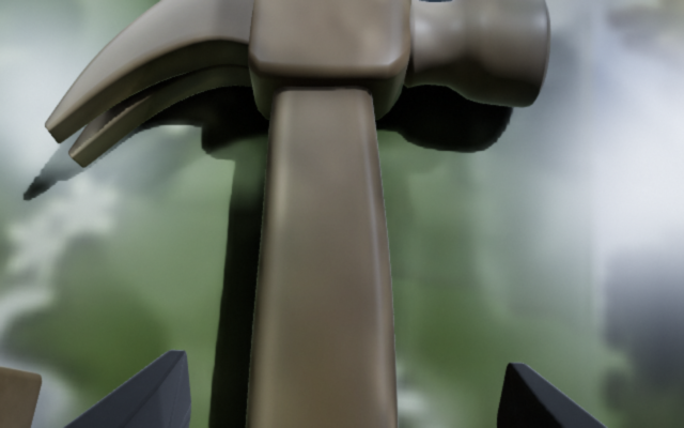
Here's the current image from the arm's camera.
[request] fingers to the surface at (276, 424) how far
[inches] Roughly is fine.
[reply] 1 in
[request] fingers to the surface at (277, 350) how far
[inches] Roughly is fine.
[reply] 1 in
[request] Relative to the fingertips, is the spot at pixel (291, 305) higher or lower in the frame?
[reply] higher
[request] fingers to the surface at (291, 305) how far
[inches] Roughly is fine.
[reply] 1 in
